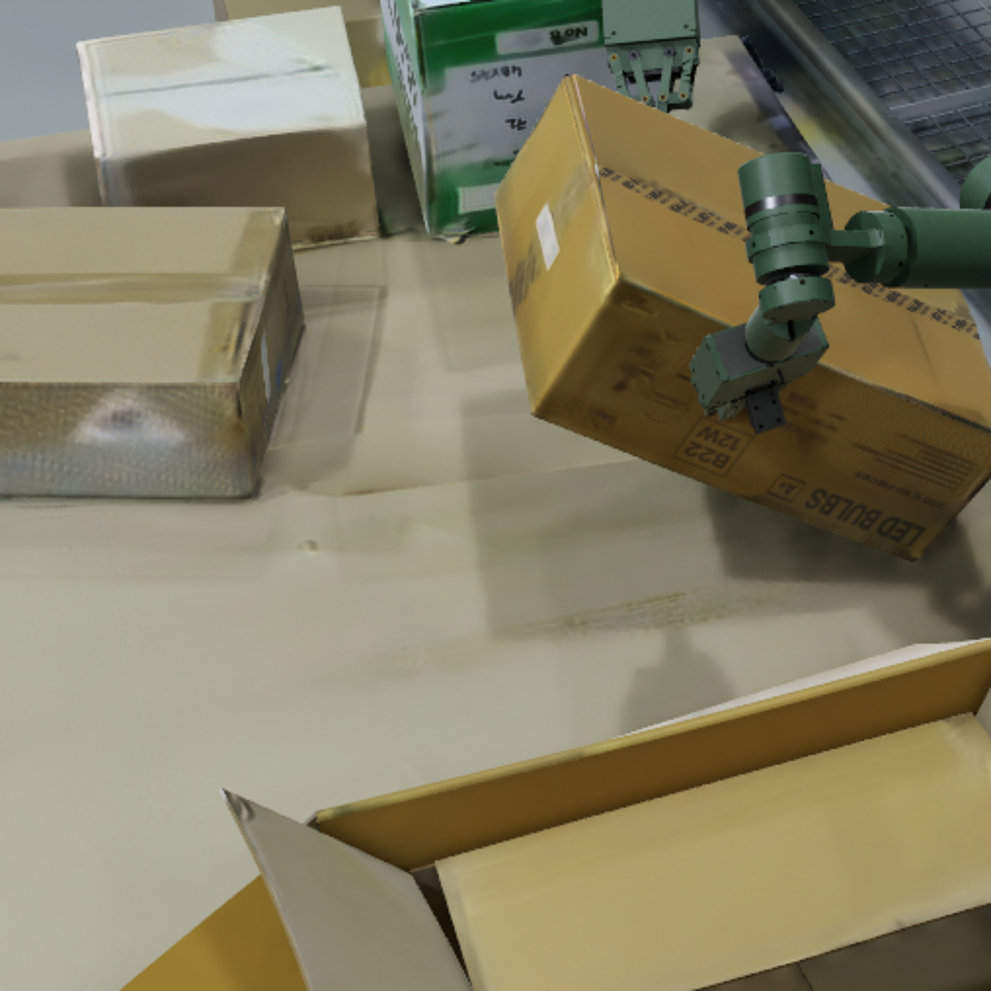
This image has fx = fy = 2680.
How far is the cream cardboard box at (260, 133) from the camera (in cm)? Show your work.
Real span ≈ 29.3 cm
Edge pixels: (93, 156), (366, 119)
Apparent span = √((366 - 93)² + (156 - 119)²) = 275 px
Distance = focal length · real span / apparent span = 2680 · 29.3 / 275 = 285.5 cm
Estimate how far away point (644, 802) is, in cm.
206.9
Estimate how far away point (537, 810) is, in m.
2.042
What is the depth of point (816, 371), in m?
2.338
